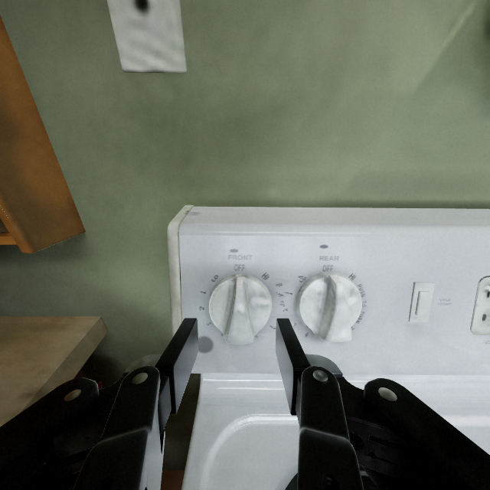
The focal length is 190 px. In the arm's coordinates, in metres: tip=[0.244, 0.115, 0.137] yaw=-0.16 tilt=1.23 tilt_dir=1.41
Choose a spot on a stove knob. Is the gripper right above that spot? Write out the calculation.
Stove knob: pixel (229, 308)
Spot straight below the gripper: (239, 459)
Offset right in the image: about -0.008 m
Offset up in the image: about 0.035 m
Image right, in the arm's axes = (cos(yaw), sin(yaw)) = (cos(-0.16), sin(-0.16)) = (0.987, -0.159)
Image up, in the arm's axes = (-sin(yaw), cos(yaw)) = (0.159, 0.987)
Move = offset right * image right + offset up * image up = -0.008 * (0.987, -0.159) + 0.035 * (0.159, 0.987) = (-0.002, 0.036) m
New position = tip + move = (0.244, 0.115) + (-0.002, 0.036) = (0.242, 0.151) m
Distance to move = sqrt((-0.002)^2 + 0.036^2) = 0.036 m
Lined up (within 0.02 m)? 0.036 >= 0.02, so no
